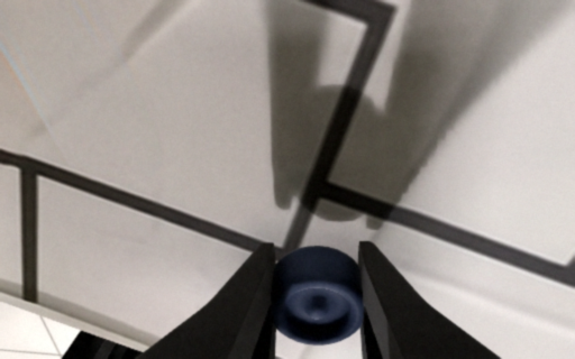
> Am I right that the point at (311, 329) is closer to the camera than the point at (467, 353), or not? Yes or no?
No
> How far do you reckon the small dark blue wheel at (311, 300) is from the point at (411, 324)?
Roughly 0.036 meters
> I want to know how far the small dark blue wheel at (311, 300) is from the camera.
Roughly 0.105 meters
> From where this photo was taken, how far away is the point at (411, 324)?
Roughly 0.072 meters
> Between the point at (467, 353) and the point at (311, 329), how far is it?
Roughly 0.052 meters
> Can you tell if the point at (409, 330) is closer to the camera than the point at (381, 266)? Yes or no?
Yes
